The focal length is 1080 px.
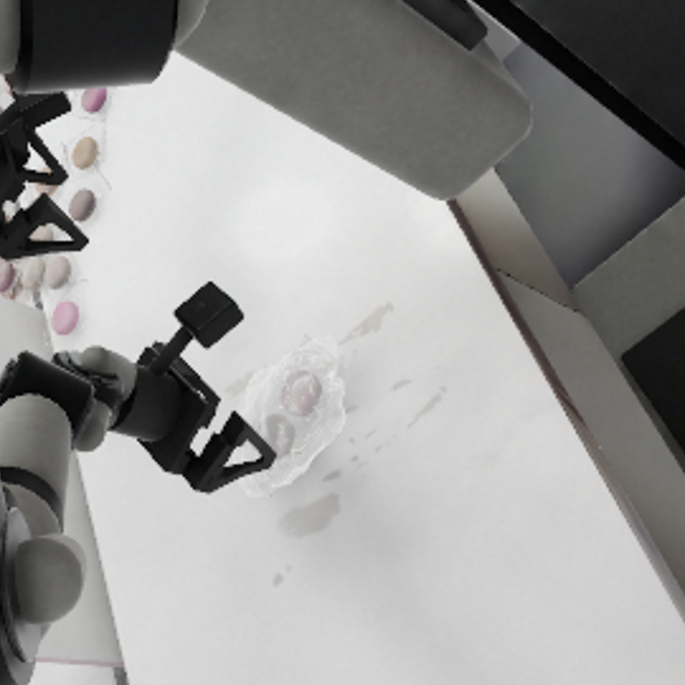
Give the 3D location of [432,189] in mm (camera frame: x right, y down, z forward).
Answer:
(59, -103, 735)

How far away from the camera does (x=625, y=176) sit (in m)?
1.698

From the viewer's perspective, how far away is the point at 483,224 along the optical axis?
1.047 m

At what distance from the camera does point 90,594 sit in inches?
41.52

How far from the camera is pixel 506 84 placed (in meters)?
0.704

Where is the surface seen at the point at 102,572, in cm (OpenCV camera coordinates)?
(-24.5, 23.3, 108.7)

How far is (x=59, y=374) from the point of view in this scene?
0.703m

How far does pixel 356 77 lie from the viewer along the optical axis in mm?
630

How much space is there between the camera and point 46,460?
593 millimetres

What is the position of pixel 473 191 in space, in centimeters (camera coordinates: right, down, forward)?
(12.7, -15.1, 109.8)

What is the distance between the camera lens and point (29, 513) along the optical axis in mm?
525

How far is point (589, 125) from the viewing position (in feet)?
5.779

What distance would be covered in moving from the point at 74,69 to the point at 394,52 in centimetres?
25.4

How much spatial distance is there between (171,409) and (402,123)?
0.304 metres
